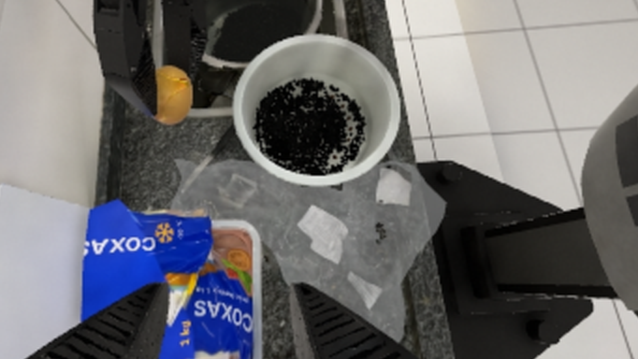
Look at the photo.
What is the depth value of the spot at (232, 300)? Use mm.
Answer:
463 mm
Between the spot at (629, 264) and the spot at (378, 68), how much farther out is the latter? Use mm.
Answer:
253 mm
Along the viewing direction, how far away is the brown potato @ (174, 86)? Use mm.
Answer:
269 mm
Depth order question: does the spot at (362, 92) come after the spot at (571, 169) going away from the camera?
Answer:
no
The spot at (324, 152) is how far from the camera? Use mm.
Answer:
644 mm
What's the range from the camera to the spot at (212, 113)? Use mm.
Answer:
654 mm
